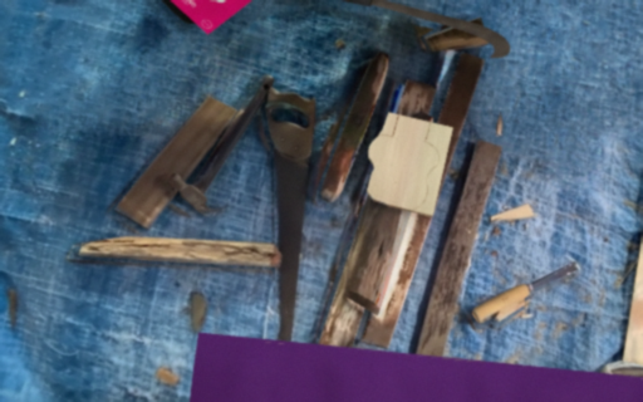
Question: What depth does the camera see the handsaw at (289, 155) at?
Answer: 236 cm

Question: depth of the surface at (309, 117)
Answer: 238 cm

Question: From the camera, how far is the long dark plank at (457, 253)?
Answer: 232 cm

Question: How far does the weathered wooden plank at (362, 287) lie from the point of view of this shot?
Answer: 227 cm

Question: Can you tell how far the surface at (418, 368) is from the camera?
Answer: 164 cm

Question: Between the weathered wooden plank at (362, 287) and the long dark plank at (457, 253), how far is it?
Answer: 20 cm

